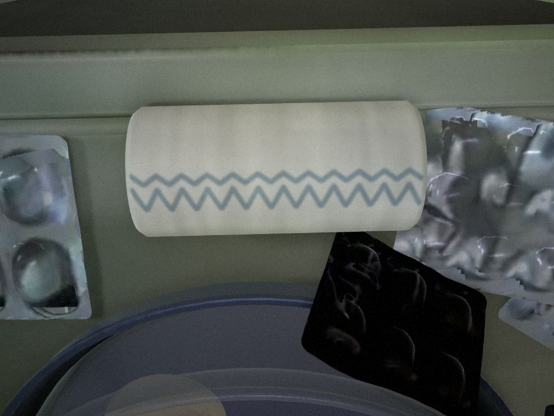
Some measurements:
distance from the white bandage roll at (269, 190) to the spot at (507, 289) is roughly 10 cm
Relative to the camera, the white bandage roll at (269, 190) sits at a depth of 15 cm.
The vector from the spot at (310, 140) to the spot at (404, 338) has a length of 7 cm.
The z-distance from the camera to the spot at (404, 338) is 17 cm.
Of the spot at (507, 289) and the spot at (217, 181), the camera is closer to the spot at (217, 181).
